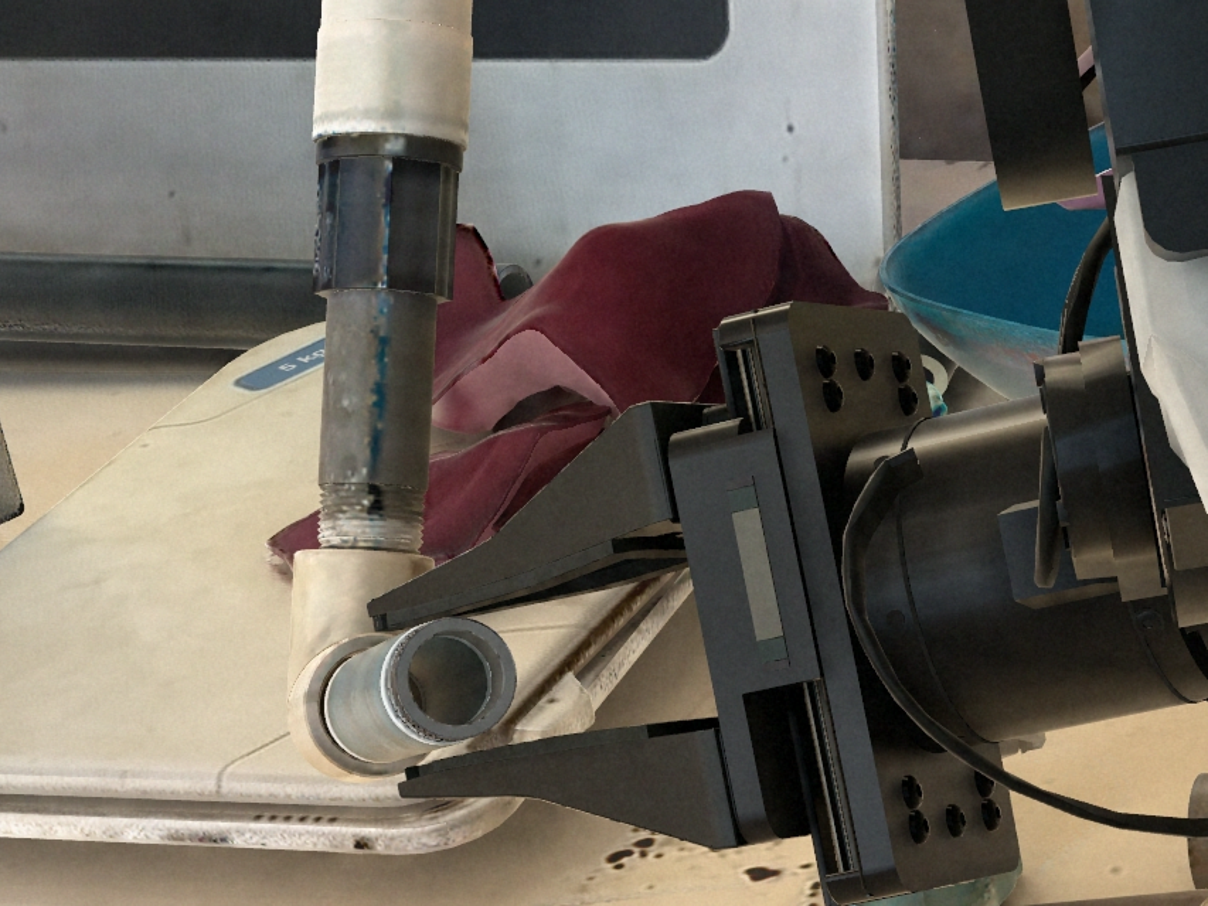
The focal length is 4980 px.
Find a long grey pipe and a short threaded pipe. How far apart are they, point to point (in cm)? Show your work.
Long grey pipe: at (374, 333), depth ~ 96.3 cm
Short threaded pipe: at (446, 700), depth ~ 89.6 cm
Offset in the image plane ~ 6.9 cm
Depth offset = 96.3 - 89.6 = 6.7 cm
Distance = sqrt(offset in the image plane**2 + depth offset**2) = sqrt(6.9**2 + 6.7**2) = 9.6 cm
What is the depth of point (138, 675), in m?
1.212
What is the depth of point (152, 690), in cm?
120.2
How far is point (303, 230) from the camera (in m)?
1.511
